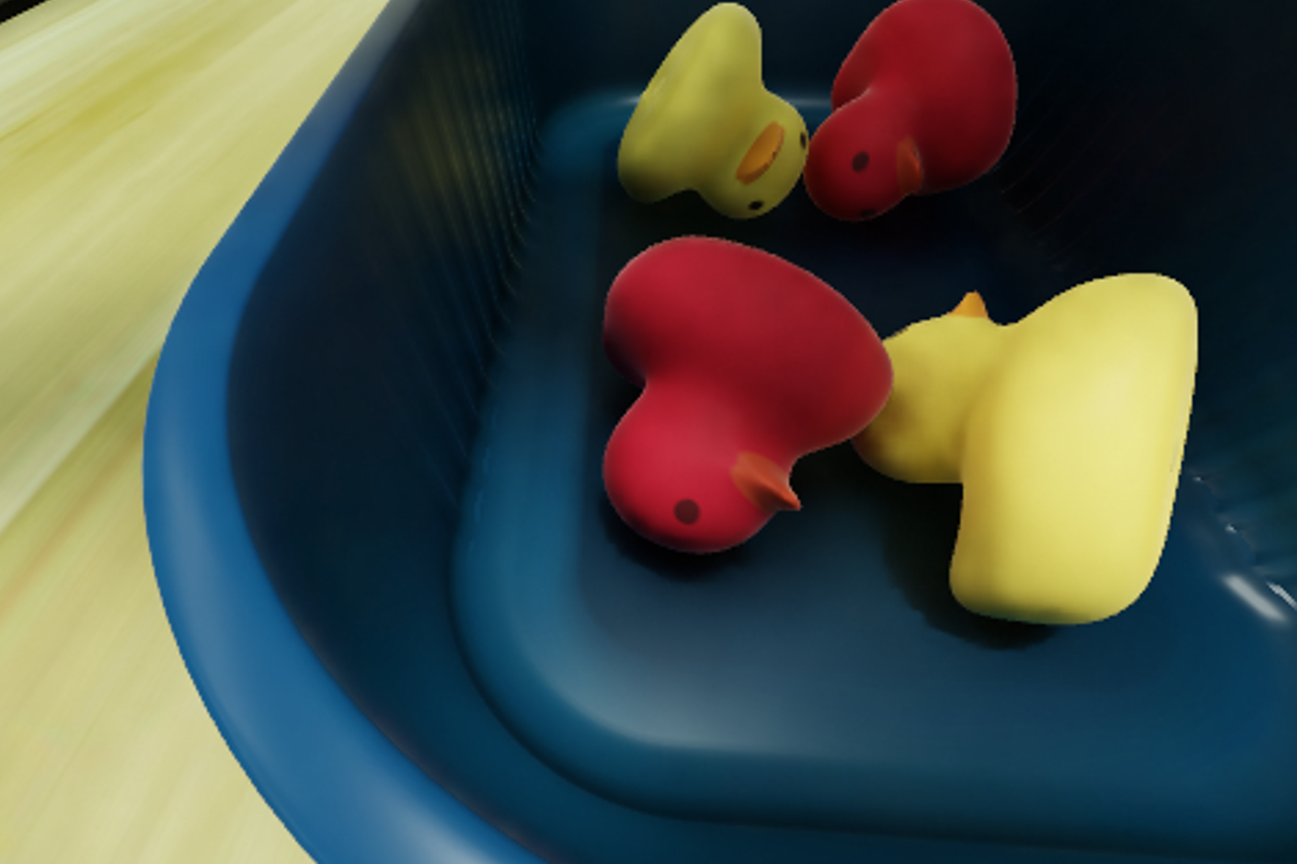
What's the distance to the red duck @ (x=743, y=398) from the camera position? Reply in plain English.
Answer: 7.4 cm from the camera.
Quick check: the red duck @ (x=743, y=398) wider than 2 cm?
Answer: Yep.
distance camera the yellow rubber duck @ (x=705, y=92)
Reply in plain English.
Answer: It's roughly 12.0 cm from the lens.
